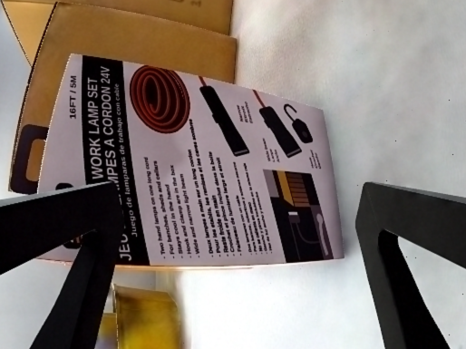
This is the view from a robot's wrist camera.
jaw tip to point (107, 51) distance = 29.0 cm
jaw tip to point (365, 72) distance = 13.8 cm
jaw tip to point (107, 167) distance = 7.3 cm
